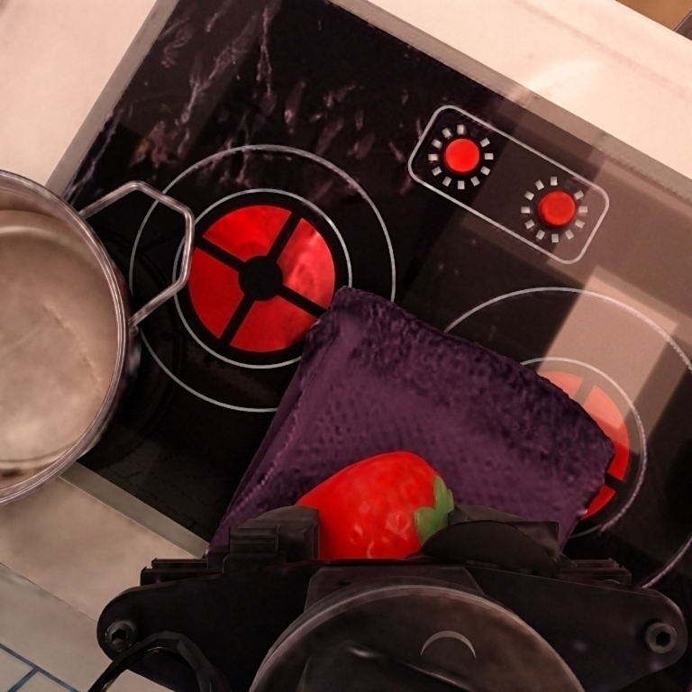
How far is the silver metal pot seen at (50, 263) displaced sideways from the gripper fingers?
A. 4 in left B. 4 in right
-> A
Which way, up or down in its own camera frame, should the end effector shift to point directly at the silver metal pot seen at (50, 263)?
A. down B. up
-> B
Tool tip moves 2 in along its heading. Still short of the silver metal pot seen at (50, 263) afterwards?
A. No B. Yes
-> A
